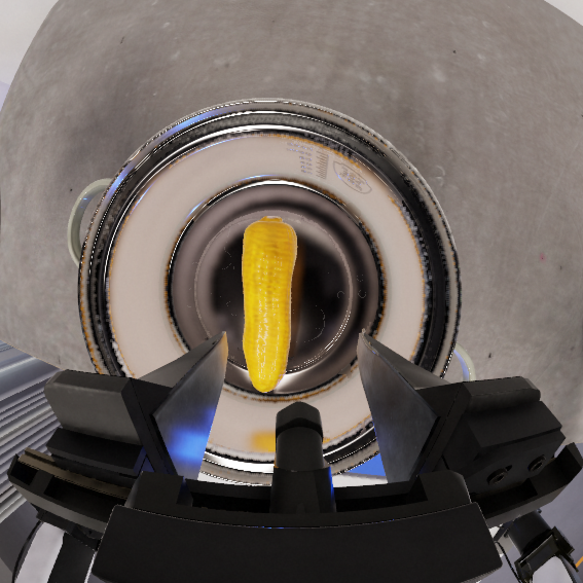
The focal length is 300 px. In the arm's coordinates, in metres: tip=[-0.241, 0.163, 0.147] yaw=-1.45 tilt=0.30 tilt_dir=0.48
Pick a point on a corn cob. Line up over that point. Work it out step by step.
Corn cob: at (265, 278)
Spot straight below the gripper: (303, 309)
Error right in the image ≈ -0.024 m
Error up in the image ≈ 0.026 m
Image right, in the arm's axes = (cos(yaw), sin(yaw)) = (cos(-1.45), sin(-1.45)) = (0.121, -0.993)
Image up, in the arm's axes = (-sin(yaw), cos(yaw)) = (0.993, 0.121)
Move = error right × image right + error up × image up = -0.024 × (0.121, -0.993) + 0.026 × (0.993, 0.121) = (0.023, 0.027) m
Target = tip + move = (-0.241, 0.163) + (0.023, 0.027) = (-0.218, 0.190) m
Length of the move = √(0.023² + 0.027²) = 0.035 m
Lined up before moving (within 0.02 m)? 0.035 ≥ 0.02, so no
